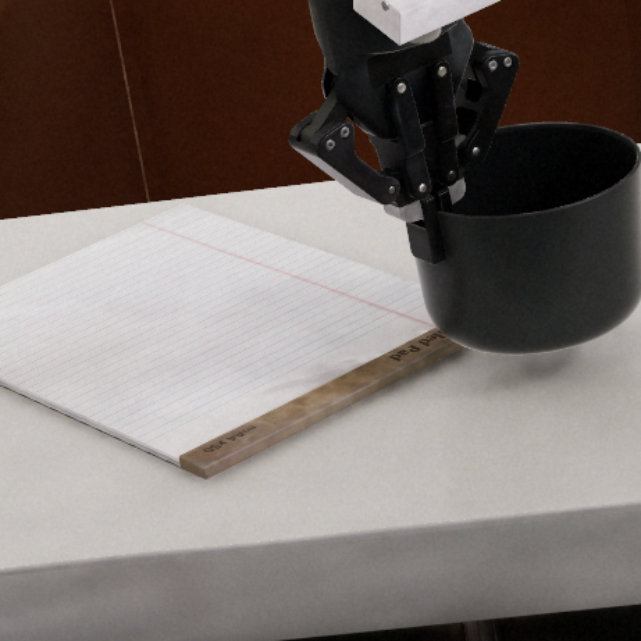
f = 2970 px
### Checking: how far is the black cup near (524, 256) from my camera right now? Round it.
5 feet, roughly.

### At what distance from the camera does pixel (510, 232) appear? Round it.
5 feet, roughly.

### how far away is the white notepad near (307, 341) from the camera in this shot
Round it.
Close to 5 feet.

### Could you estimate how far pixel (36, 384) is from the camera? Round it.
5 feet or so.

